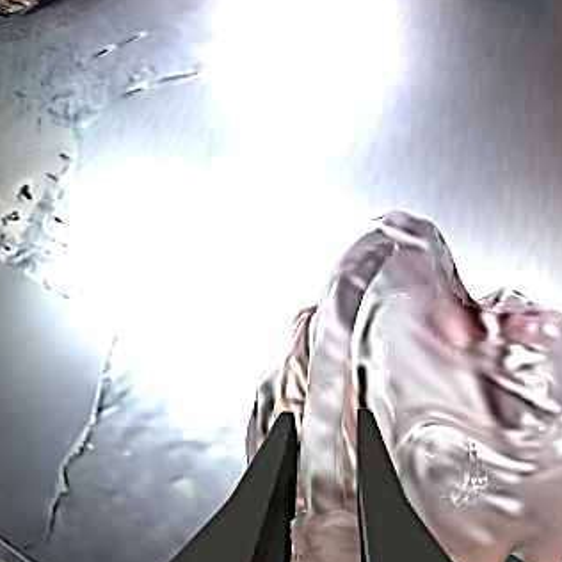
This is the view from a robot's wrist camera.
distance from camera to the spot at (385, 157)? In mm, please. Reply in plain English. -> It's 328 mm away.
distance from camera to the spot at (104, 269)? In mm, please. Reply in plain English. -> It's 344 mm away.
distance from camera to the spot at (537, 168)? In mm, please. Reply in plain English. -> It's 305 mm away.
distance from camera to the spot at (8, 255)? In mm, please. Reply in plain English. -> It's 363 mm away.
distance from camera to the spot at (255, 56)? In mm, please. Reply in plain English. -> It's 370 mm away.
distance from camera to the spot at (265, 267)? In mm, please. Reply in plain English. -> It's 323 mm away.
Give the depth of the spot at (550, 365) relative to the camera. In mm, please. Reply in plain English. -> Depth: 148 mm.
